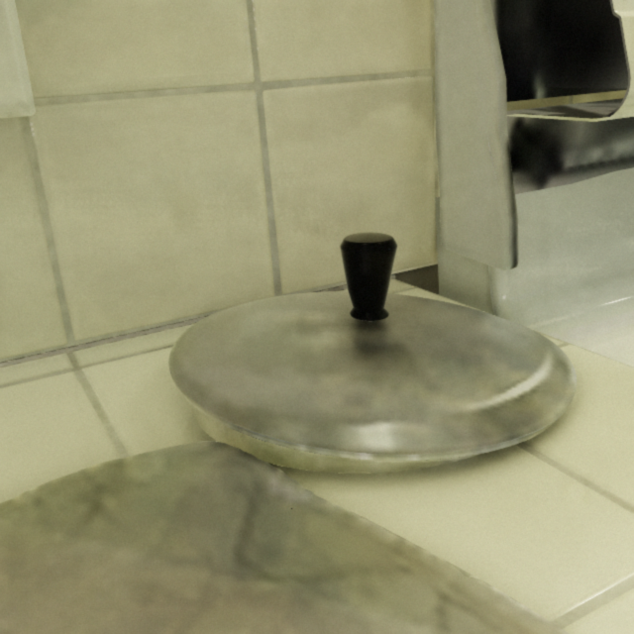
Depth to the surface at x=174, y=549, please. 6.5 in
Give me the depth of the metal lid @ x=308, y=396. 8.6 in
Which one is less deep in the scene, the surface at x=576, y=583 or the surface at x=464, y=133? The surface at x=576, y=583
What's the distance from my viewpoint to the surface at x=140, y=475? 7.8 in
